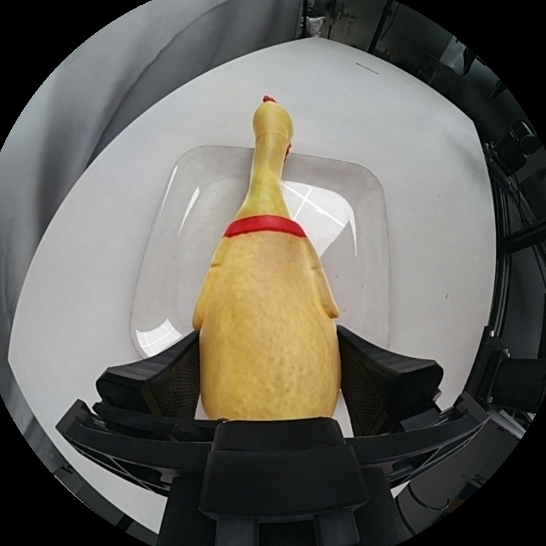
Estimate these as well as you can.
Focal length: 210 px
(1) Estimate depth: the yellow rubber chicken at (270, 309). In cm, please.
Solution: About 8.5 cm from the camera.
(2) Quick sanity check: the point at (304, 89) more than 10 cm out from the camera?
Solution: Yes
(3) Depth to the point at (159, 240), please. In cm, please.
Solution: Roughly 17.2 cm.
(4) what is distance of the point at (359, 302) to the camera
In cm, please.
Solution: 17.7 cm or so.
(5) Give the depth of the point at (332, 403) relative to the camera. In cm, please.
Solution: Maybe 7.9 cm.
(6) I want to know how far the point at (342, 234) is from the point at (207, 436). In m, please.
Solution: Around 0.194 m, point to point.
